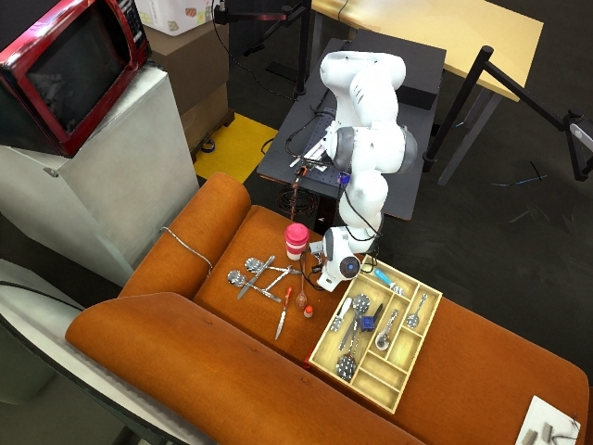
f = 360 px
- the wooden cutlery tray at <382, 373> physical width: 0.30 m
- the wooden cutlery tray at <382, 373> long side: 0.45 m
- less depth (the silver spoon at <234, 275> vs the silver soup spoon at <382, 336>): the silver soup spoon
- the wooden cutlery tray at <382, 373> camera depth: 1.19 m
